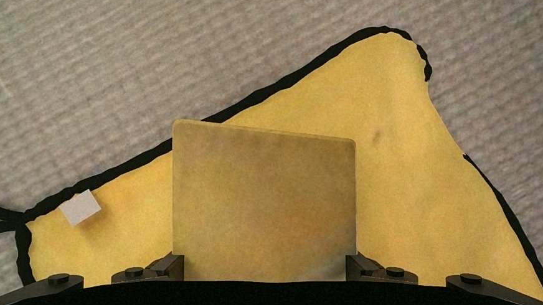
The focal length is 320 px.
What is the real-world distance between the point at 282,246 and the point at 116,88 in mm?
151

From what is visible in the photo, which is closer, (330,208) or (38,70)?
(330,208)

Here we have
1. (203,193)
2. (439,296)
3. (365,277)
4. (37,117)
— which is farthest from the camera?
(37,117)

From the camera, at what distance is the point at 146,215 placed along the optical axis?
0.649 ft

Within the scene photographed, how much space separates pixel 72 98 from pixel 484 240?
270 mm

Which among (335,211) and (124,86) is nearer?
(335,211)

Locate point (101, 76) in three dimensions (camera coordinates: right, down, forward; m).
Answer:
(-0.107, -0.048, 0.202)

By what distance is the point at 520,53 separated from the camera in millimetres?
211

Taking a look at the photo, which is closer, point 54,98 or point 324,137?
point 324,137

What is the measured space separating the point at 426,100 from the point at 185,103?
5.94 inches

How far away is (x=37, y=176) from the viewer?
19.9cm

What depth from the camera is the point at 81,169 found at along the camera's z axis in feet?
0.656

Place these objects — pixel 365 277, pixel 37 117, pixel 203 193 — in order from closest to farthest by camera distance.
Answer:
1. pixel 365 277
2. pixel 203 193
3. pixel 37 117

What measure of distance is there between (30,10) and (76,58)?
0.042 metres

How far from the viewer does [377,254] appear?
20.0 centimetres

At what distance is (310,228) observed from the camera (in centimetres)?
12.0

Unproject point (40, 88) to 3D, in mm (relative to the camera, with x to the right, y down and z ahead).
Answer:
(-145, -40, 201)

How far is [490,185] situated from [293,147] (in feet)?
0.511

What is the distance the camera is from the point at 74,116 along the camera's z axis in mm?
201

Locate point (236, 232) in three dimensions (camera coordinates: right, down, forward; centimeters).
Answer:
(-1.3, 3.0, 12.0)

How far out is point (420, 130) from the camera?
20.2cm

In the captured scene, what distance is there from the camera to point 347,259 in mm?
117

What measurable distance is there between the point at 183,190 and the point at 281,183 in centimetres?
3.7
